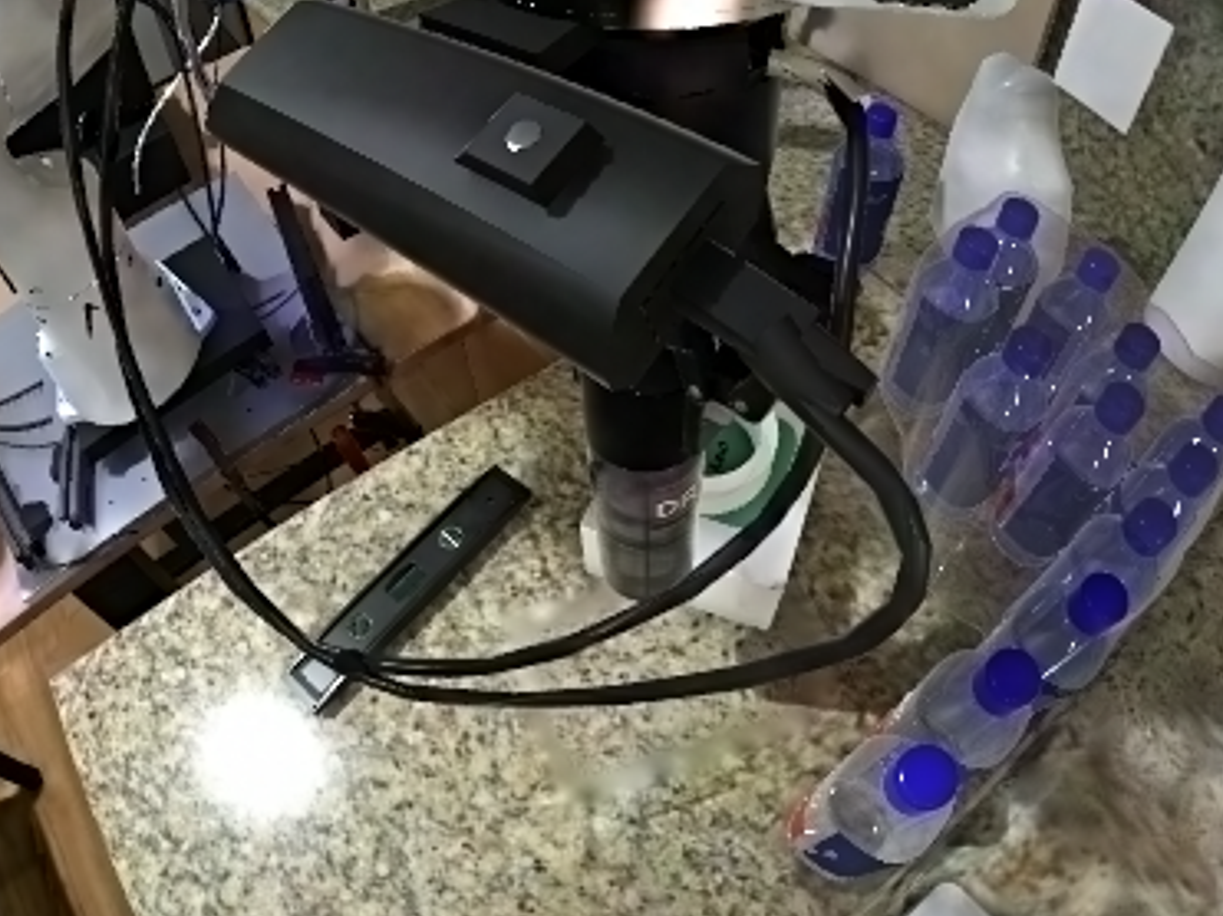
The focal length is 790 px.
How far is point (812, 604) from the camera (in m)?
0.55
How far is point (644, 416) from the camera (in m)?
0.28
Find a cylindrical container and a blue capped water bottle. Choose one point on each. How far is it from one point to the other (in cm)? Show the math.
Cylindrical container: pixel (637, 532), depth ≈ 35.2 cm
Blue capped water bottle: pixel (832, 838), depth ≈ 36.3 cm
Difference across the image ≈ 18.5 cm
Depth difference = 36.3 - 35.2 = 1.1 cm
Straight-line distance = √(difference across the image² + depth difference²) = √(18.5² + 1.1²) = 18.5 cm
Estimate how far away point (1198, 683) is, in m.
0.39
